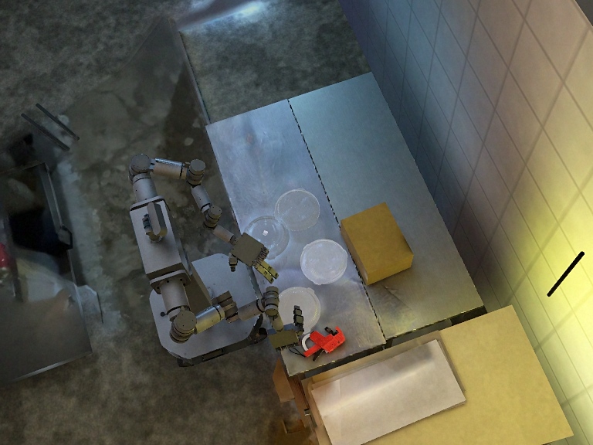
Say the depth of the white sheet at (362, 393). Roughly is fine. Spell it out.
Answer: three hundred thirty-nine centimetres
What distance is there between the white sheet at (362, 393) and the brown cardboard sheet at (361, 361)? Roughly is fine. Spell it out.
Answer: sixteen centimetres
Distance of the carton at (376, 263) from camera < 280 centimetres? Yes or no?
Answer: no
What's the distance from my viewpoint to the surface at (346, 381)? Roughly is fine. Spell it out.
Answer: three hundred forty-two centimetres
The surface at (370, 416): more than 500 centimetres from the lens or not? Yes or no?
Answer: no
Estimate the distance from the camera to the brown cardboard sheet at (361, 361). Roughly is fine. Spell it out.
Answer: three hundred forty-seven centimetres
please estimate depth for the surface at (373, 200)
Roughly is fine. Spell it out.
Answer: three hundred eighty centimetres
farther from camera: the surface at (388, 339) or the surface at (180, 365)?
Answer: the surface at (180, 365)
